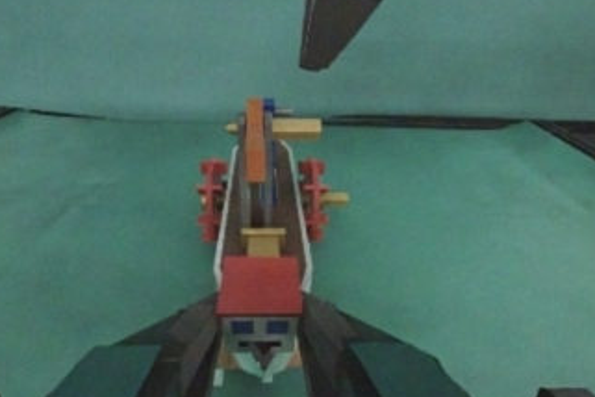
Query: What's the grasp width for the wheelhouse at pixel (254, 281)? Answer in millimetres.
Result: Approx. 33 millimetres.
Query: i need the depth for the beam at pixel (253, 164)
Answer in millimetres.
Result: Approx. 127 millimetres.
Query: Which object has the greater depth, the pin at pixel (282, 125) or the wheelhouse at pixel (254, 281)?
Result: The pin.
